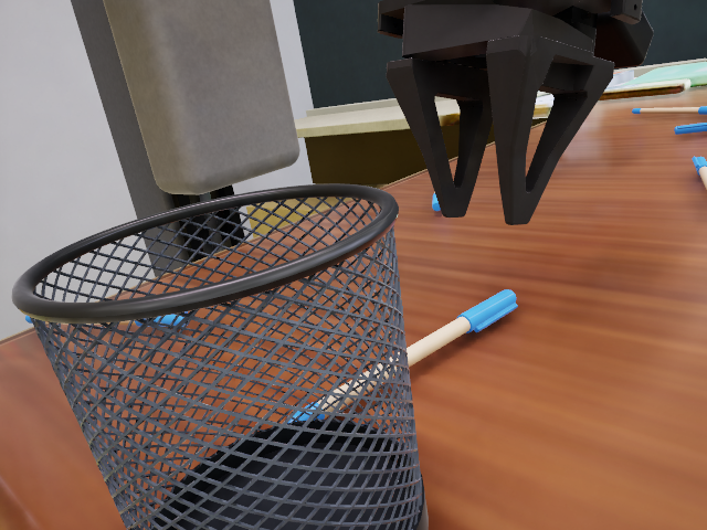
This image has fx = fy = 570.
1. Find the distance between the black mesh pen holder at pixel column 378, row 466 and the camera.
0.192 m
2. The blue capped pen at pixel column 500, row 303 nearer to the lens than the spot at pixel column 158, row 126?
yes
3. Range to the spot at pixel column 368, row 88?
1.857 m
